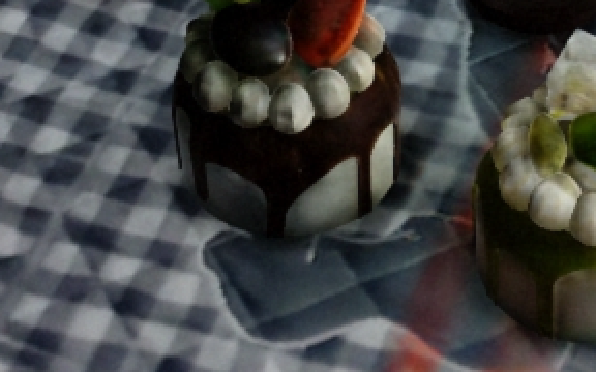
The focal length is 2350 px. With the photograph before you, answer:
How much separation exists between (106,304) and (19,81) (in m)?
0.099

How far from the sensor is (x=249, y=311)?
67.7 centimetres

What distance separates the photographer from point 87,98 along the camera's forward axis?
0.739 metres

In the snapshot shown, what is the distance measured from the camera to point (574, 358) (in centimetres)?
66.1

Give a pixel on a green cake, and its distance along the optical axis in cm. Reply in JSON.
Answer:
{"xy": [565, 267], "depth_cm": 64.3}

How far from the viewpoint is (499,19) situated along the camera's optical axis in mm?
751

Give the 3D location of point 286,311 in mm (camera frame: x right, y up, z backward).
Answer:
(-3, -36, -676)

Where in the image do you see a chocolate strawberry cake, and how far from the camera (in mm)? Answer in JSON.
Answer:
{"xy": [299, 75], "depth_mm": 669}

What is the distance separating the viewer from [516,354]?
2.173ft

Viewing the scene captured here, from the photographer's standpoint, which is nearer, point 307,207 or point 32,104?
point 307,207

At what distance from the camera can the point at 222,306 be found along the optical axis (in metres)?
0.678

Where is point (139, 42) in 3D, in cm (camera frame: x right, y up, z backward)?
(-5.1, 4.6, -75.5)

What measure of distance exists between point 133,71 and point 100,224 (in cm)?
6.6

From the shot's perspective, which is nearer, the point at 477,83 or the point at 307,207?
the point at 307,207

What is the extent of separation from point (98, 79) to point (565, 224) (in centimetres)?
17.7

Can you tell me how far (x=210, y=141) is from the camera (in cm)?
67.7

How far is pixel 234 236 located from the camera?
2.285ft
